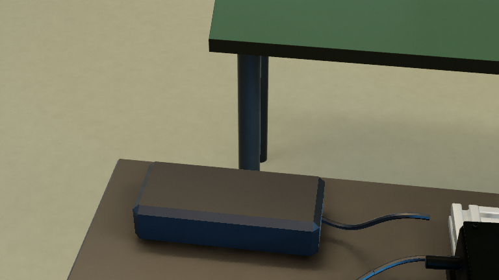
Measured along its longest side, the power supply brick is about 13.9 centimeters.
In camera coordinates, the power supply brick has a depth of 63.8 centimeters.
